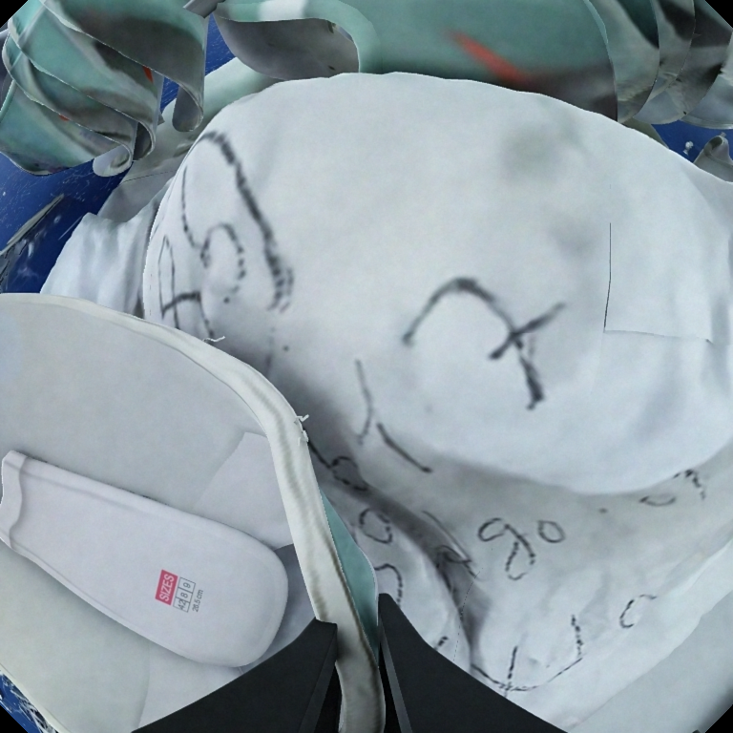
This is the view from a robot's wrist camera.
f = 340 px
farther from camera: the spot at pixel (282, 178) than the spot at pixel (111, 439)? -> no
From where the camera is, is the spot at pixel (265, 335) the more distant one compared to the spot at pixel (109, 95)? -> no
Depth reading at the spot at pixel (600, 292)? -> 7.1 centimeters
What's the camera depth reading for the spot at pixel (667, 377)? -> 6.7 centimeters
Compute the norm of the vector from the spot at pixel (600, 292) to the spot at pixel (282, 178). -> 9.0 centimeters
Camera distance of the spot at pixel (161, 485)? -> 12.9 centimeters
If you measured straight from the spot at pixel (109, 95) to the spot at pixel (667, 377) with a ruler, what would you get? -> 32.8 centimeters
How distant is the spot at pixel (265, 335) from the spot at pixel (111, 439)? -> 8.7 centimeters
